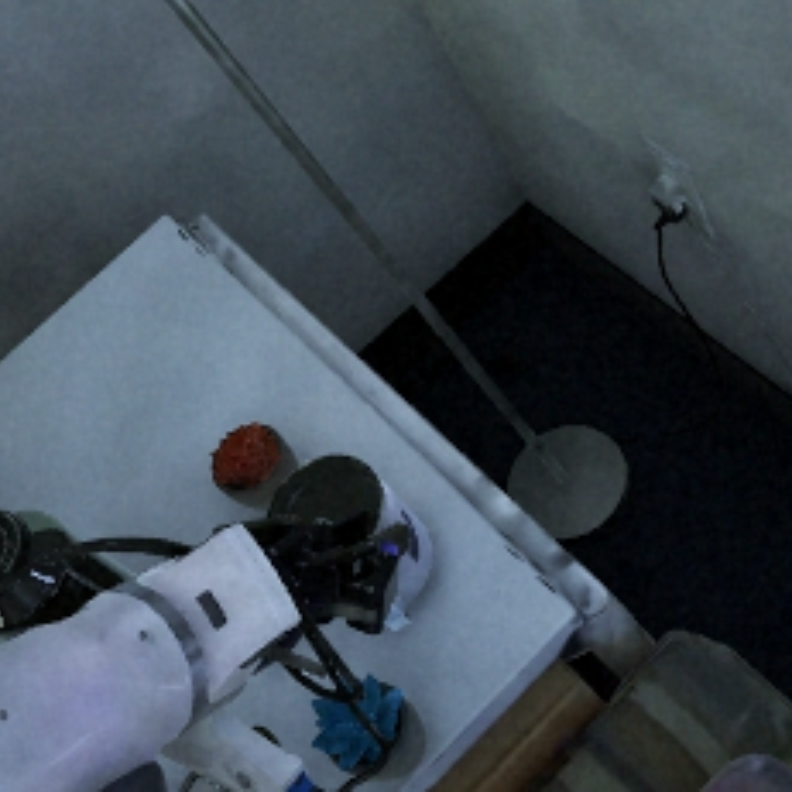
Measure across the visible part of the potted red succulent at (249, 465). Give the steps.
Physical size ≈ 6.0 cm
Edges: (228, 497), (274, 431)
Apparent size = √((274 - 228)² + (497 - 431)²) = 80 px
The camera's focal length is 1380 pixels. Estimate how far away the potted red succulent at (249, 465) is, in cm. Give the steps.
Depth = focal length × physical size / apparent size = 1380 × 6.0 / 80 = 103.5 cm
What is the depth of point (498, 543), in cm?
100.5
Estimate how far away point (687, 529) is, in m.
1.704
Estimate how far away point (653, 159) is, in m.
1.384
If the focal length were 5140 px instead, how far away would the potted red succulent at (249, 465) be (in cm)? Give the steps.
Depth = focal length × physical size / apparent size = 5140 × 6.0 / 80 = 385.5 cm
